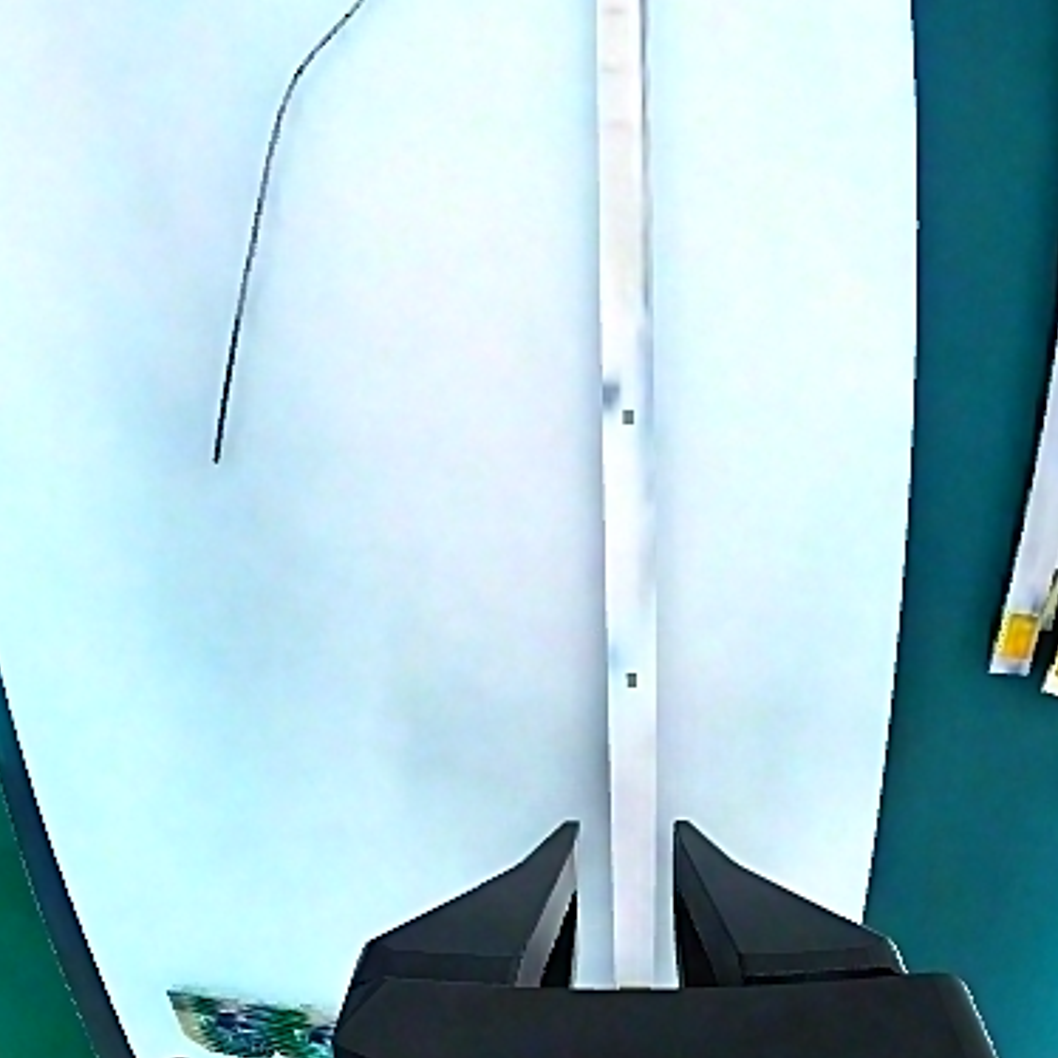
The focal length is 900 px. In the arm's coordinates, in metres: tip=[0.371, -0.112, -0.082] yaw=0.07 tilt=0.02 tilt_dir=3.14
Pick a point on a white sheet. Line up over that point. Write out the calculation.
White sheet: at (422, 536)
Spot straight below the gripper: (627, 821)
Gap right in the image ≈ -0.038 m
Gap up in the image ≈ 0.060 m
Image right, in the arm's axes = (cos(yaw), sin(yaw)) = (cos(0.07), sin(0.07)) = (0.998, 0.070)
Image up, in the arm's axes = (-sin(yaw), cos(yaw)) = (-0.070, 0.998)
Move = gap right * image right + gap up * image up = -0.038 * (0.998, 0.070) + 0.060 * (-0.070, 0.998) = (-0.042, 0.057) m
Goal = tip + move = (0.371, -0.112) + (-0.042, 0.057) = (0.329, -0.055) m
Distance to move = sqrt((-0.042)^2 + 0.057^2) = 0.071 m
Lined up already (within 0.02 m)? 0.071 >= 0.02, so no
